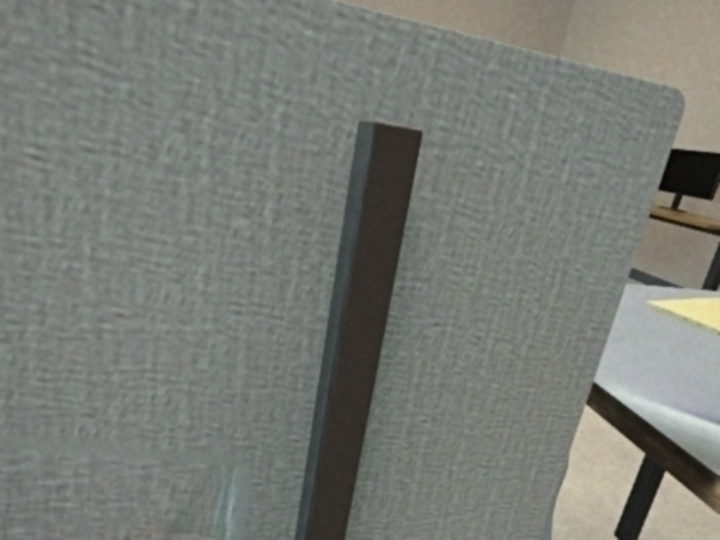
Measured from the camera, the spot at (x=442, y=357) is 254 millimetres away.
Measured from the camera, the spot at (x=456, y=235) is 233 millimetres away.
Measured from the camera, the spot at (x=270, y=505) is 252 millimetres away.
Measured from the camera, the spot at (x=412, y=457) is 271 millimetres away.
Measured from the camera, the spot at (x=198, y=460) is 231 millimetres away.
